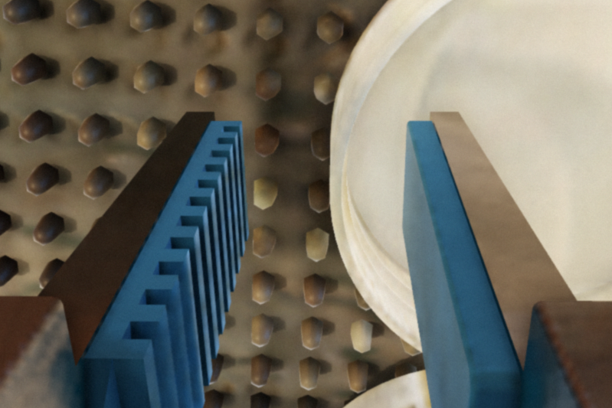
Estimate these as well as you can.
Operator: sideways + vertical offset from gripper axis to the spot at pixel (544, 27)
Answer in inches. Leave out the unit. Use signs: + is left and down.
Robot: -1.2, -0.6
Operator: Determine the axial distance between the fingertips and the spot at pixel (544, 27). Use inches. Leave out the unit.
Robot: 0.6
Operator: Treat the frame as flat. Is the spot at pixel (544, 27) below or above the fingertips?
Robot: above
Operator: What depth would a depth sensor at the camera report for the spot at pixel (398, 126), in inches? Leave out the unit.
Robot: 4.0
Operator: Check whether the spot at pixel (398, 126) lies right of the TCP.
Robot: yes
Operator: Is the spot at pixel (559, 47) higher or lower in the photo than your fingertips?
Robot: higher
